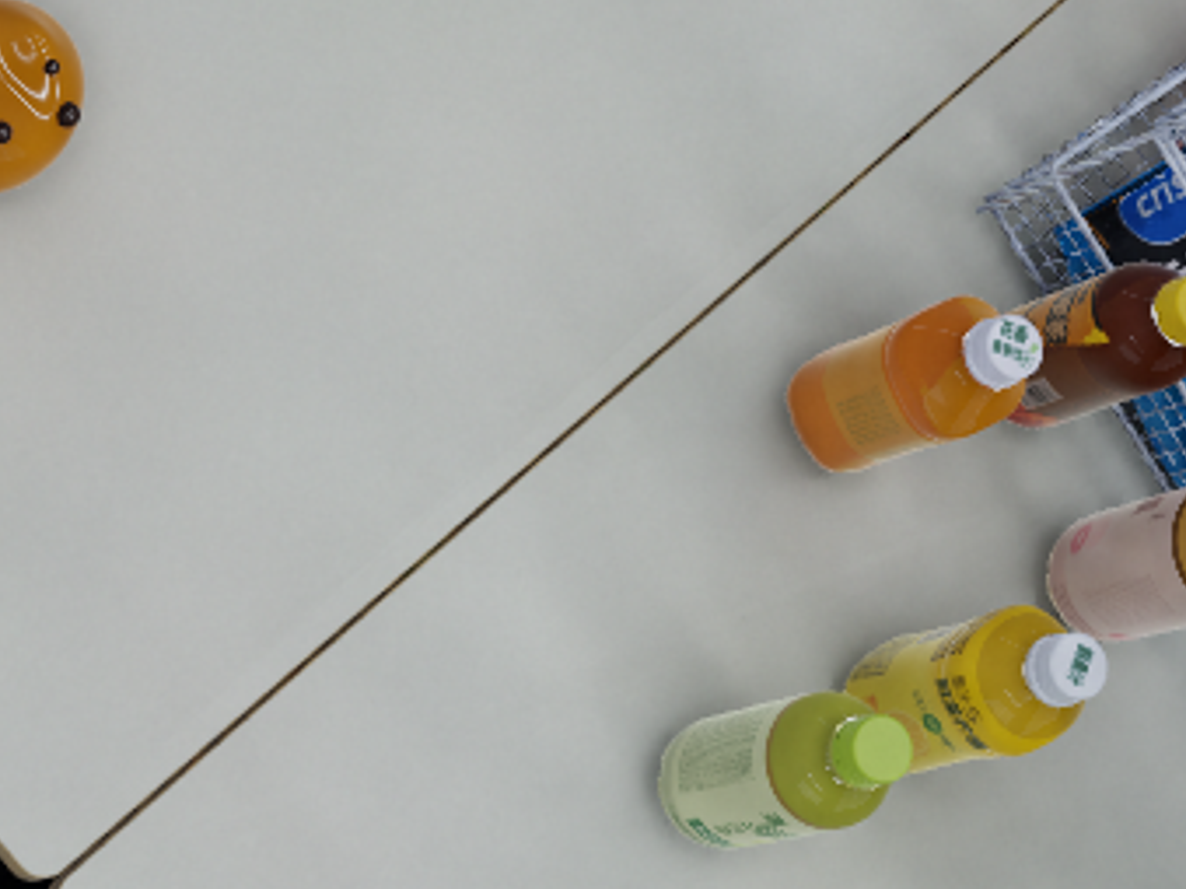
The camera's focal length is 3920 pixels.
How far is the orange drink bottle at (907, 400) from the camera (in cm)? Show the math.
Actual size: about 5.6 cm
Edges: (879, 329), (926, 447)
Size in the image = sqrt((926 - 879)^2 + (447 - 329)^2) = 127 px
Distance = focal length * actual size / size in the image = 3920 * 5.6 / 127 = 172.9 cm
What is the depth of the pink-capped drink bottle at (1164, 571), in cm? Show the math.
Actual size: about 6.0 cm
Edges: (1147, 501), (1179, 629)
Size in the image = sqrt((1179 - 1147)^2 + (629 - 501)^2) = 132 px
Distance = focal length * actual size / size in the image = 3920 * 6.0 / 132 = 178.2 cm
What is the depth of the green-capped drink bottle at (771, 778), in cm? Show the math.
Actual size: about 5.8 cm
Edges: (755, 707), (786, 839)
Size in the image = sqrt((786 - 755)^2 + (839 - 707)^2) = 136 px
Distance = focal length * actual size / size in the image = 3920 * 5.8 / 136 = 167.2 cm
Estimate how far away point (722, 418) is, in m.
1.799
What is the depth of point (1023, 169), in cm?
189.2
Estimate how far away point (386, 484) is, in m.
1.723
